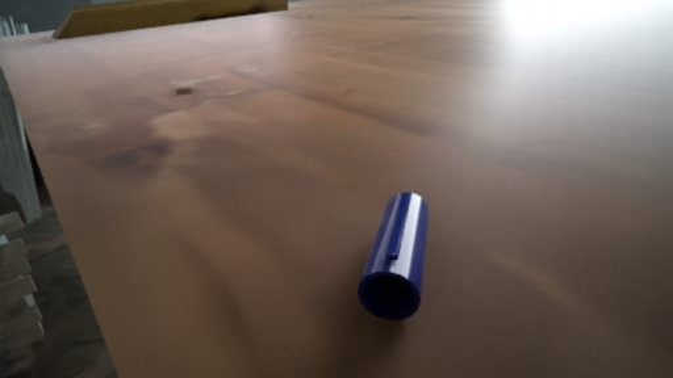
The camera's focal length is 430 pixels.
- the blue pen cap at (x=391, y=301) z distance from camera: 0.11 m.
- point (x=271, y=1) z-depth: 0.94 m.
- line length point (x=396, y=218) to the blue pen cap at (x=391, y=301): 0.02 m.
